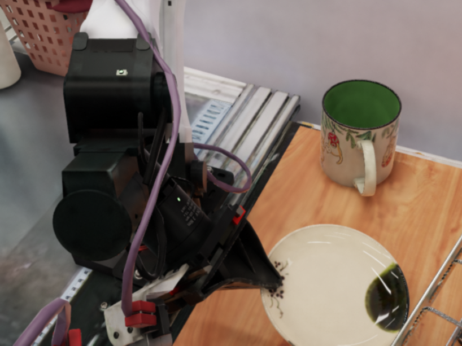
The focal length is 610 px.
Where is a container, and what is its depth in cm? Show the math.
Location: (359, 104)
Opposite edges: (350, 187), (365, 79)
Span in the image = sqrt((365 - 350)**2 + (187 - 79)**2) = 109 px
Real span ~ 14.7 cm
Distance from the camera = focal length * real span / span in the image = 610 * 14.7 / 109 = 82.3 cm
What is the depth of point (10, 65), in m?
0.98
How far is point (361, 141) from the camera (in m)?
0.77
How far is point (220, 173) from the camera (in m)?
0.82
